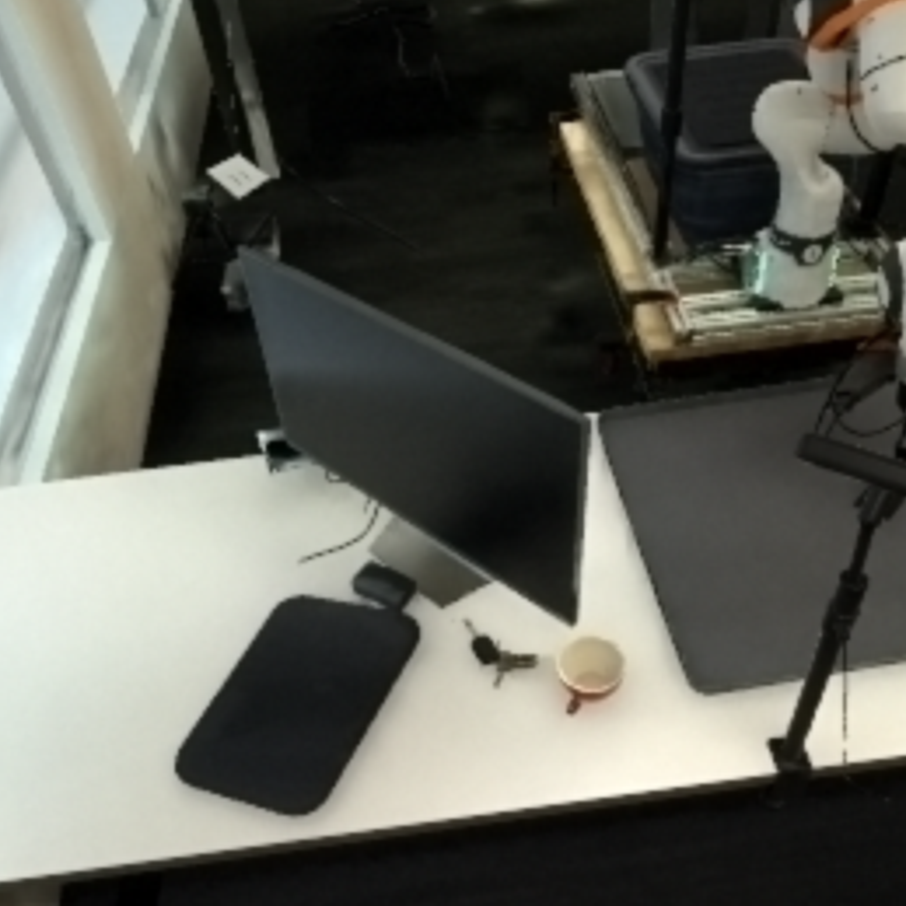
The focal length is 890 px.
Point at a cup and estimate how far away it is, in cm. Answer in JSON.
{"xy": [585, 669], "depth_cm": 127.9}
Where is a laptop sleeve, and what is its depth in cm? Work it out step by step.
Location: (309, 701)
Endpoints: (238, 800), (353, 604)
Apparent span = √((353 - 238)² + (800 - 604)²) = 227 px
True span ≈ 33.8 cm
Depth = focal length · true span / apparent span = 890 · 33.8 / 227 = 132.5 cm
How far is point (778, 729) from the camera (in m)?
1.207
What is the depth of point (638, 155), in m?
2.306
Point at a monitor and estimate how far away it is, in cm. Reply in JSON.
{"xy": [491, 491], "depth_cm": 116.1}
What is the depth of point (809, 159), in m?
1.578
